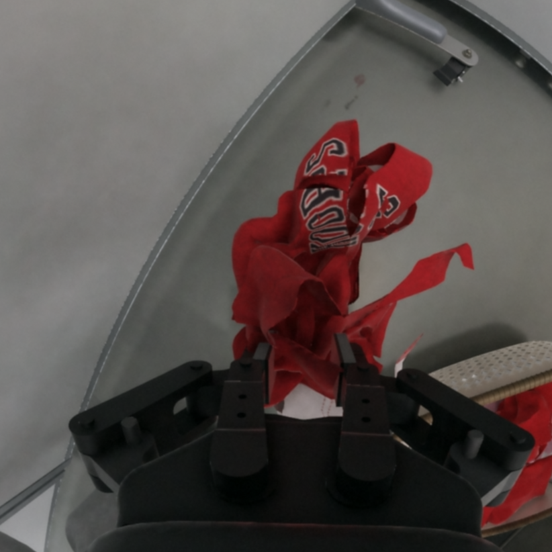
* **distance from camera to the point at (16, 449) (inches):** 9.5
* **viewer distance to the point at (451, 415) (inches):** 2.9
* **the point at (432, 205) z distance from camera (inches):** 14.6
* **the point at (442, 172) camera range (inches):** 14.4
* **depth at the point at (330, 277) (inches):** 6.6
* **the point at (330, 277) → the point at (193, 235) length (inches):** 11.7
